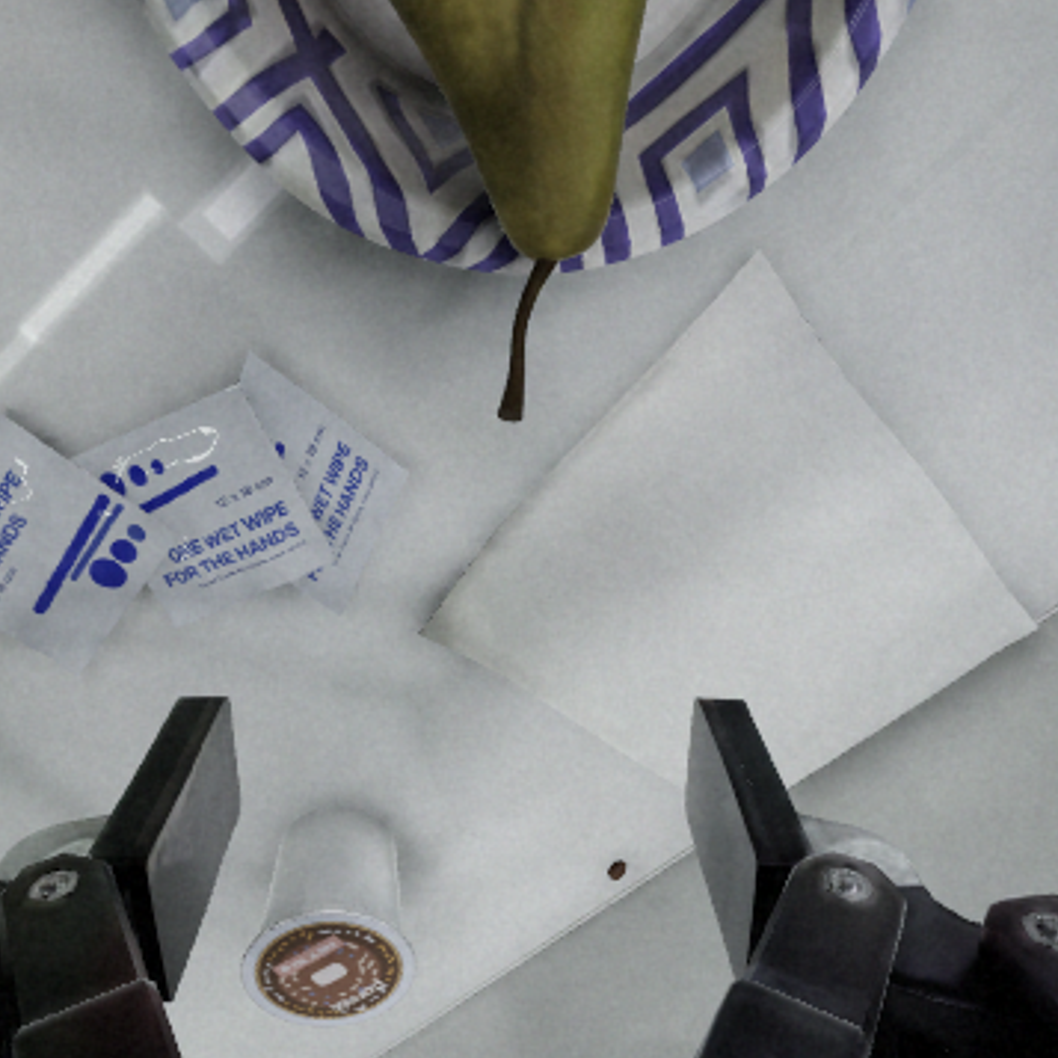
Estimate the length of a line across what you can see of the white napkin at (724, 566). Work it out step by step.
Actual span ~ 12.7 cm
Endpoints: (542, 702), (897, 439)
Span in the image = sqrt((897 - 542)**2 + (702 - 439)**2) = 442 px
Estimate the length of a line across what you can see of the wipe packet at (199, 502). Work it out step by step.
Actual span ~ 5.5 cm
Endpoints: (153, 420), (251, 595)
Span in the image = sqrt((251 - 153)**2 + (595 - 420)**2) = 201 px
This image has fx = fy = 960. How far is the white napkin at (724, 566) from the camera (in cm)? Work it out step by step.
Distance from the camera = focal length * actual span / span in the image = 960 * 12.7 / 442 = 27.6 cm
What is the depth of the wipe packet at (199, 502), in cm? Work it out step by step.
Distance from the camera = focal length * actual span / span in the image = 960 * 5.5 / 201 = 26.3 cm
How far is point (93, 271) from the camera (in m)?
0.222
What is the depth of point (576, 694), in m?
0.294
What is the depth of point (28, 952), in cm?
9.3
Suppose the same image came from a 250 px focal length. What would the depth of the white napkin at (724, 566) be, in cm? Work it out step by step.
Distance from the camera = focal length * actual span / span in the image = 250 * 12.7 / 442 = 7.2 cm
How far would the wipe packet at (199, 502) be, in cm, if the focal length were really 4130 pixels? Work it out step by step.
Distance from the camera = focal length * actual span / span in the image = 4130 * 5.5 / 201 = 113.0 cm
